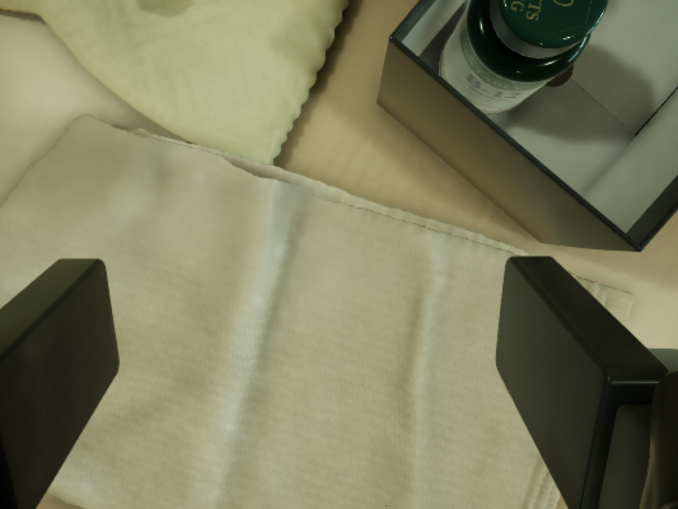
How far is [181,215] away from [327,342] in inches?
4.15

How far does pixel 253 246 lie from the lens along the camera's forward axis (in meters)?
0.300

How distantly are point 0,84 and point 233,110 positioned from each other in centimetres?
13.6

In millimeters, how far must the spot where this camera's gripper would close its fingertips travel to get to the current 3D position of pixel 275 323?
220

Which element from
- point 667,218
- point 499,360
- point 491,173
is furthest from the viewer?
point 491,173

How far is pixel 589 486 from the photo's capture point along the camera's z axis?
0.067 metres

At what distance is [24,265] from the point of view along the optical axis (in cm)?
31.3

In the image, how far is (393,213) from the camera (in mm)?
319

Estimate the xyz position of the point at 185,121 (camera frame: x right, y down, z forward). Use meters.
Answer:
(-0.083, -0.072, 0.312)

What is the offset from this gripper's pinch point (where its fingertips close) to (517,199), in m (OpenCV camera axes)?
(0.088, -0.034, 0.168)

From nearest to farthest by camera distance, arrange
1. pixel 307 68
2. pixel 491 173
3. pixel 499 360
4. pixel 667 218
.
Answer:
pixel 499 360 → pixel 667 218 → pixel 491 173 → pixel 307 68

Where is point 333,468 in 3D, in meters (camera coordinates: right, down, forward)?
(-0.003, 0.119, 0.324)

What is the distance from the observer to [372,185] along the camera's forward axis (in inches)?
12.74

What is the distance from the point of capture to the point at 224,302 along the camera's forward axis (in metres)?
0.308

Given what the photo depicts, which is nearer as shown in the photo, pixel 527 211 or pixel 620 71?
pixel 527 211

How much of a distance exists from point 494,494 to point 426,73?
23.0 centimetres

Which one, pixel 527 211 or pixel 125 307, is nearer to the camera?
pixel 527 211

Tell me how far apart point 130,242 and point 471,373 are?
0.197 metres

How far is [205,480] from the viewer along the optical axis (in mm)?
316

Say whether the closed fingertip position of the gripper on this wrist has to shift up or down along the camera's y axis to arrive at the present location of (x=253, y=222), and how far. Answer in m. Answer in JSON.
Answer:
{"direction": "up", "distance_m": 0.025}

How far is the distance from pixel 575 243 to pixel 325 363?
0.469ft

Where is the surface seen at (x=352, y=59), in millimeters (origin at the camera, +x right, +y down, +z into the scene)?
(8, -107, 321)

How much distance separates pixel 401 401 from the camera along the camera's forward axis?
12.46 inches

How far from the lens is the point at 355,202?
31.9 centimetres

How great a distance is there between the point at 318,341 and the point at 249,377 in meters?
0.042

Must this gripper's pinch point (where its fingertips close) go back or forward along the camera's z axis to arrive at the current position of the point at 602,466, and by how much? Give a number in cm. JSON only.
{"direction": "back", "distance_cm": 3.9}

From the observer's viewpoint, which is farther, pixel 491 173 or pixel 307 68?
pixel 307 68
